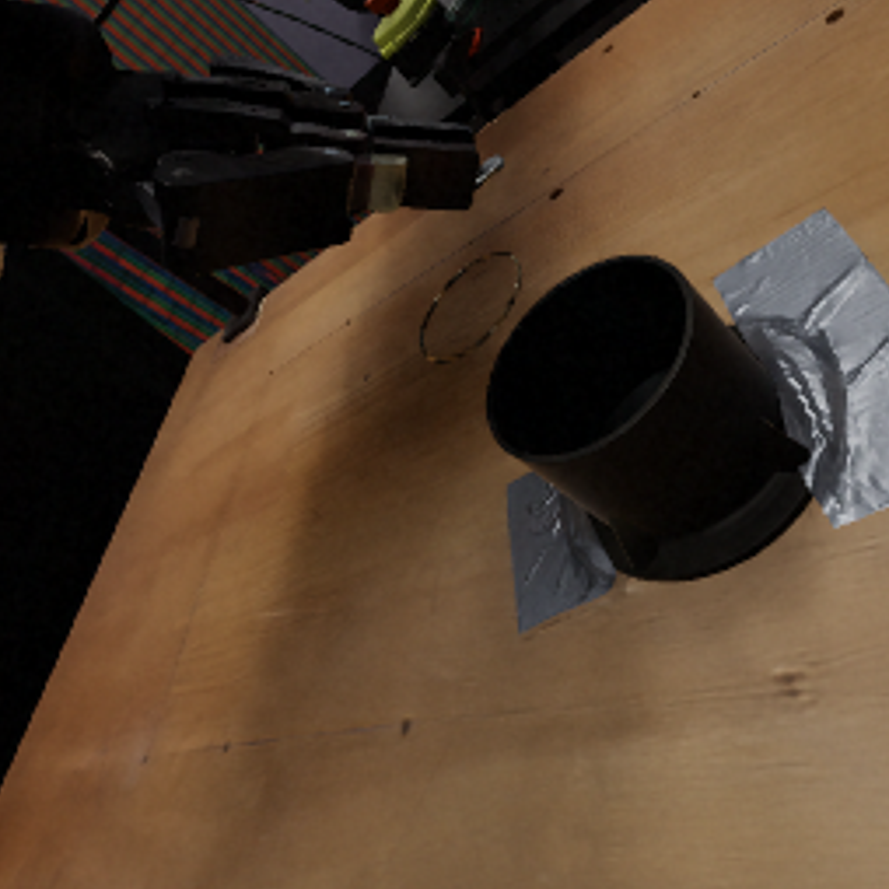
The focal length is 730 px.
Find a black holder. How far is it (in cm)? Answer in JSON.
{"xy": [670, 414], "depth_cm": 20.5}
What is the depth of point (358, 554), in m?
0.383
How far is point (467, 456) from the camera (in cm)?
36.1
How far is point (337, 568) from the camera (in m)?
0.391
